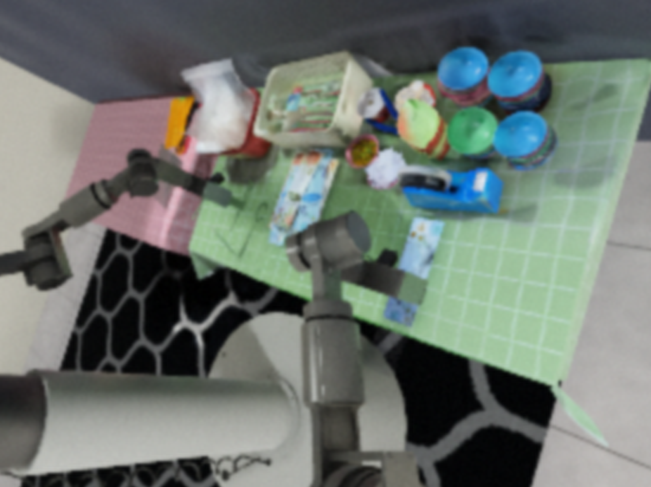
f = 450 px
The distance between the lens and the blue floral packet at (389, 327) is 89.4 cm.
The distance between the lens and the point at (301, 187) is 110.0 cm.
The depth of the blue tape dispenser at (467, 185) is 83.7 cm.
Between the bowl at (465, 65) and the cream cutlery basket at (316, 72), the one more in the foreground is the bowl.
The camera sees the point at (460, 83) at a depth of 85.1 cm.
